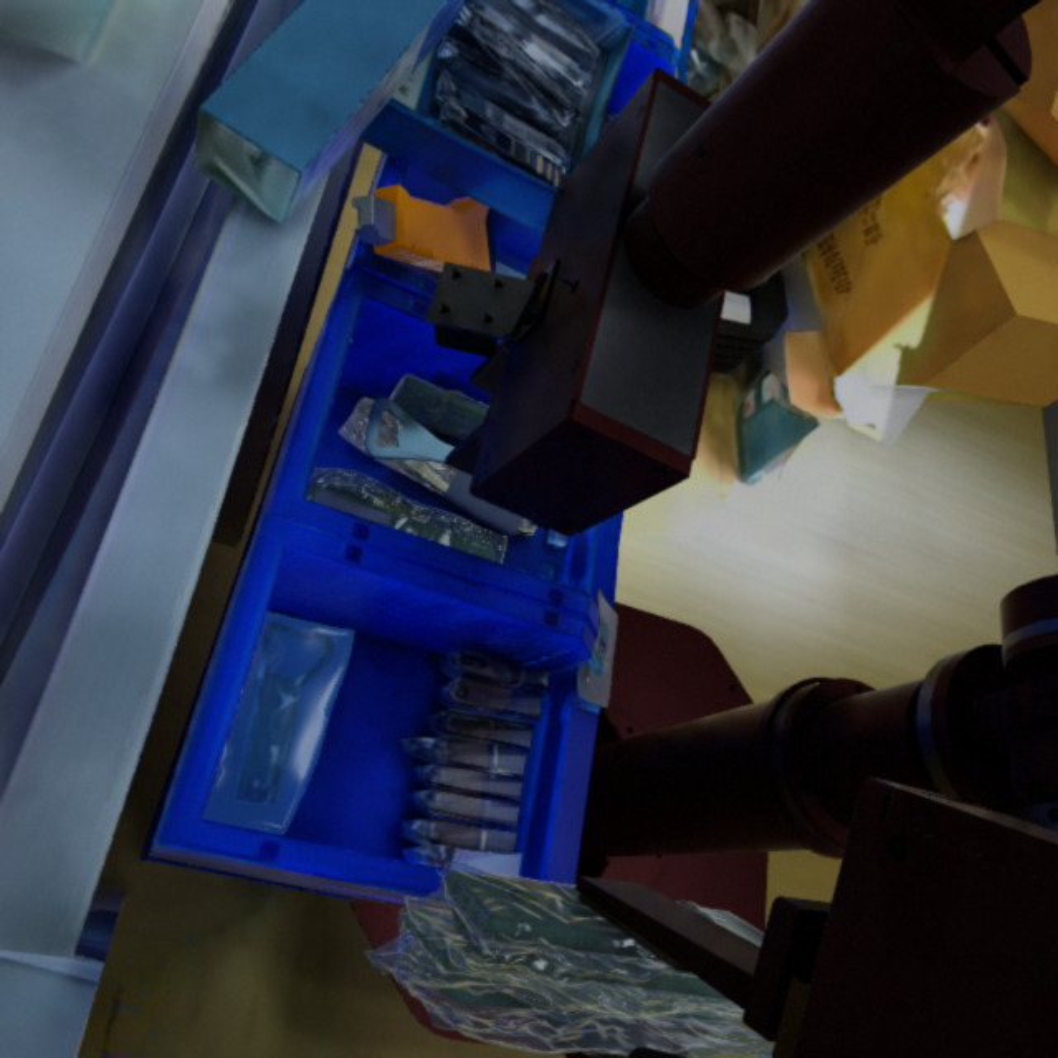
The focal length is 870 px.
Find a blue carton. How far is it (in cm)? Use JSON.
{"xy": [323, 109], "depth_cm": 32.1}
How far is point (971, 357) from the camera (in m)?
1.319
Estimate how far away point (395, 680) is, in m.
0.408
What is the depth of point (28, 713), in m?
0.485
